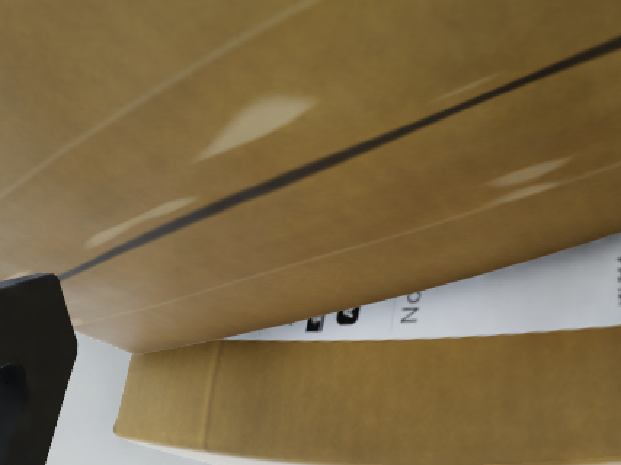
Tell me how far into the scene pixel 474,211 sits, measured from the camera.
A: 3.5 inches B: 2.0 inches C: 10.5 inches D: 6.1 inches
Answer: A
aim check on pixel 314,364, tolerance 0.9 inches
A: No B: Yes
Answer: A
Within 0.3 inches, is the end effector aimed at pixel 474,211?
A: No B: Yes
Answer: A
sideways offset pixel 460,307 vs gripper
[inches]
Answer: right: 0.8 inches
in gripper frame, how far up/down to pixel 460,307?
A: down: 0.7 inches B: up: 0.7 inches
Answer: A
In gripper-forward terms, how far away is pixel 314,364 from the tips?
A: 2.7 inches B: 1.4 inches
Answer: B
